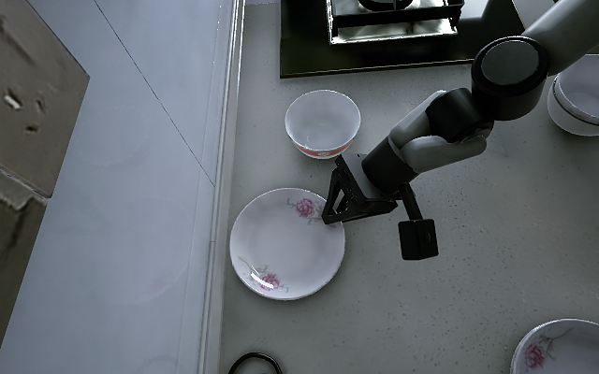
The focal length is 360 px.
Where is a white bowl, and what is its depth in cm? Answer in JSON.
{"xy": [576, 128], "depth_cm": 49.9}
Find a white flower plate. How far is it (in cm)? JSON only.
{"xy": [292, 268], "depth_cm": 47.2}
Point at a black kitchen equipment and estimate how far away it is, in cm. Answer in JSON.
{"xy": [452, 7], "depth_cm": 58.7}
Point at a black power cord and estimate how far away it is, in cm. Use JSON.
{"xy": [260, 356], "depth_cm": 42.7}
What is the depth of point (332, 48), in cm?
64.6
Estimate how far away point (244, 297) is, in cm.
46.7
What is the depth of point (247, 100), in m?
0.619
